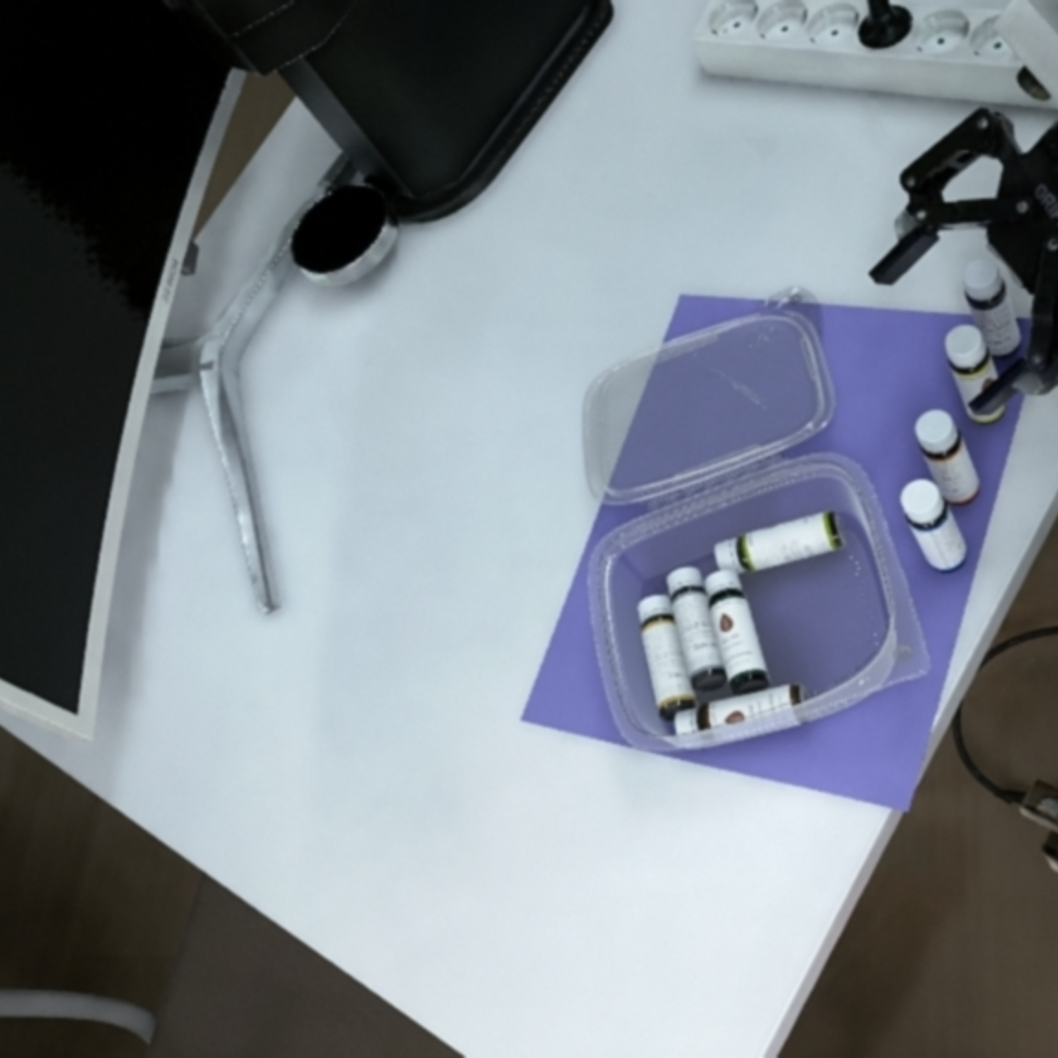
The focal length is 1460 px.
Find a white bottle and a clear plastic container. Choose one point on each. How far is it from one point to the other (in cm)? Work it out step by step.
White bottle: at (658, 638), depth ≈ 89.1 cm
Clear plastic container: at (698, 421), depth ≈ 95.0 cm
Gap in the image plane ≈ 13.9 cm
Depth gap = 95.0 − 89.1 = 5.9 cm
Distance = √(gap in the image plane² + depth gap²) = √(13.9² + 5.9²) = 15.1 cm
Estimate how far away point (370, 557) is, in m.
1.046
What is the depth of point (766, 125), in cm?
108.3
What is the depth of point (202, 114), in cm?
114.5
